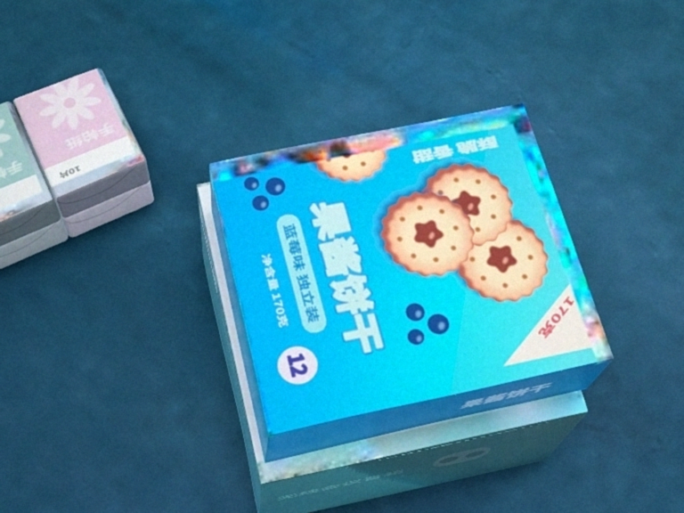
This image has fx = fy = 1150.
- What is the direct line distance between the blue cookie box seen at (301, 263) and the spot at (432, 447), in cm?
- 11.0 cm.
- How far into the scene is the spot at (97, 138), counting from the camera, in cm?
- 65.2 cm.
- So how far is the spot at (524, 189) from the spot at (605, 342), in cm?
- 8.4 cm.
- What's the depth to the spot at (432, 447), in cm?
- 55.2 cm.
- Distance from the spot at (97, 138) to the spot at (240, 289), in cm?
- 17.7 cm.
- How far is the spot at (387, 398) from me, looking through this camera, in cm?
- 50.8 cm.
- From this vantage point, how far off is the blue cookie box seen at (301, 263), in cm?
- 53.3 cm.
